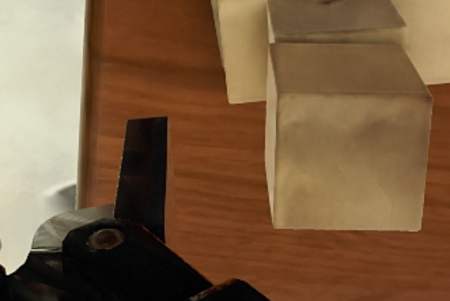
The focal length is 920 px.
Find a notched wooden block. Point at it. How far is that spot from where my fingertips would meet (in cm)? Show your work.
Where the fingertips would meet: pixel (369, 131), depth ≈ 17.2 cm
Notched wooden block: pixel (343, 19), depth ≈ 20.6 cm
Ahead = object depth - fingertip depth = 20.6 - 17.2 = 3.4 cm
Right of the fingertips ≈ 0.1 cm
Down from the fingertips ≈ -2.1 cm
Distance = √(ahead² + right² + down²) = √(3.4² + 0.1² + (-2.1)²) = 4.0 cm
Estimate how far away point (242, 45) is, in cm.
23.1
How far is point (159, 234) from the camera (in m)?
0.126
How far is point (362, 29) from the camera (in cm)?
19.9
